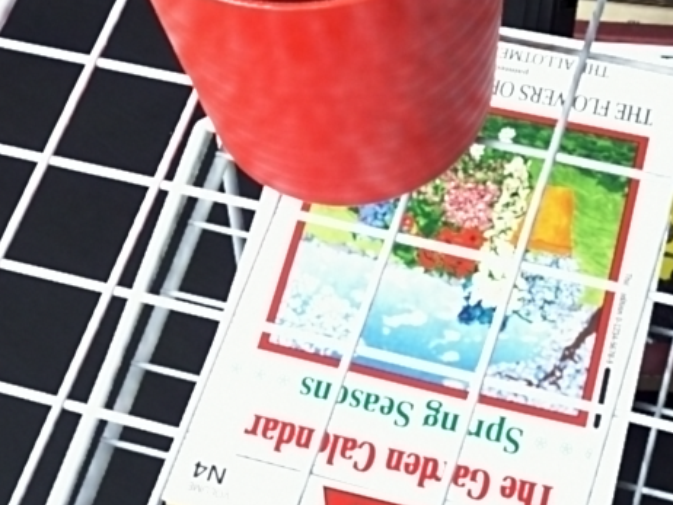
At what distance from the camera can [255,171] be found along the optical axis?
374 millimetres

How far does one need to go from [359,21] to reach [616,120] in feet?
0.966

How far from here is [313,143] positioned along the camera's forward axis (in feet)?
1.143

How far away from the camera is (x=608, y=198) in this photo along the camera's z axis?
575mm

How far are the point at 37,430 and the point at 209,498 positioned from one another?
0.845 ft

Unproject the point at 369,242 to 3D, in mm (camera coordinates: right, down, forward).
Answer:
(11, -3, 572)

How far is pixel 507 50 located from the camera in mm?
602

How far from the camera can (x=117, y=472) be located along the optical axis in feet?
2.505

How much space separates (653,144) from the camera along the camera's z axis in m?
0.583

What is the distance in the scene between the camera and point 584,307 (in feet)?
1.832

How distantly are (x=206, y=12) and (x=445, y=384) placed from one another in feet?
0.848

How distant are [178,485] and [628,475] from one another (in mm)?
268

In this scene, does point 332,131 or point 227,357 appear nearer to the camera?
point 332,131

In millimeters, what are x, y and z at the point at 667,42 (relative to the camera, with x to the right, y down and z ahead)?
(152, -96, 805)

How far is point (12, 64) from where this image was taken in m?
0.866

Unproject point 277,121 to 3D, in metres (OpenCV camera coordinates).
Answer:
(-0.011, -0.025, 0.343)

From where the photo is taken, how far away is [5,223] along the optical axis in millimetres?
825

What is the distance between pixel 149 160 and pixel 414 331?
30.6 cm

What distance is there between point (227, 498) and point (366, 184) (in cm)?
19.4

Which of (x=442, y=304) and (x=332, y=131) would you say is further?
(x=442, y=304)
